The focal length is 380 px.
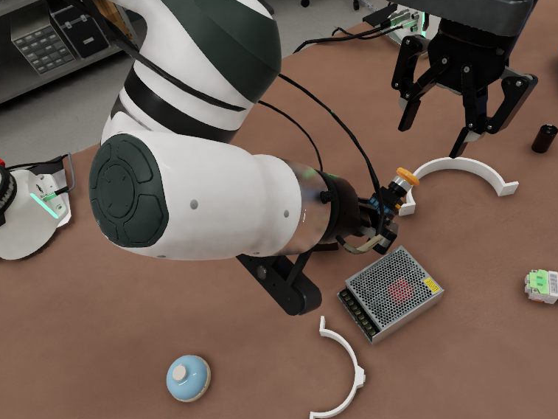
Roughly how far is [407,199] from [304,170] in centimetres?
39.7

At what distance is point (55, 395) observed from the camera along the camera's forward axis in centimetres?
60.3

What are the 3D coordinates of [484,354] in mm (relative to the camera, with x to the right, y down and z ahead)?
(285, 201, 522)

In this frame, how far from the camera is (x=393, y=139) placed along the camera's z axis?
77.3 cm

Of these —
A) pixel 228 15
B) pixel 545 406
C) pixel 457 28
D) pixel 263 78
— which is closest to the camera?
pixel 228 15

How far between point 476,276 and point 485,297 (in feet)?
0.111

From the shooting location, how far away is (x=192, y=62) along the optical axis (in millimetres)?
256

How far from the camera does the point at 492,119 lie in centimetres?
38.0

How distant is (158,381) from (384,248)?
0.420 m

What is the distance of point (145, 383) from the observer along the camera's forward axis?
0.587 metres

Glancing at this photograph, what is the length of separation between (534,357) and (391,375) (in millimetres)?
190

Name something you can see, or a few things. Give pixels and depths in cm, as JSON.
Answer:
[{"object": "white curved bracket", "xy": [357, 379], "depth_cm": 51.1}, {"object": "white curved band", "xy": [494, 181], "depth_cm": 65.5}, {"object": "black capacitor", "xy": [538, 143], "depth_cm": 67.4}, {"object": "silver power supply", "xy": [393, 293], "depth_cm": 55.0}, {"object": "switch", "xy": [393, 202], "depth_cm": 48.9}, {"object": "blue round button", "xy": [180, 373], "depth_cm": 53.9}]

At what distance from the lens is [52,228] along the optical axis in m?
0.785

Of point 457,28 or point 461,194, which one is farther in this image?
point 461,194

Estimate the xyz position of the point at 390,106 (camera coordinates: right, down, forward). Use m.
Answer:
(0.245, -0.227, 0.827)

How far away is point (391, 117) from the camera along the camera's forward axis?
0.808 m

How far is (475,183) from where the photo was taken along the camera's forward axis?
67.8cm

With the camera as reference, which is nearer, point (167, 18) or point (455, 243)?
point (167, 18)
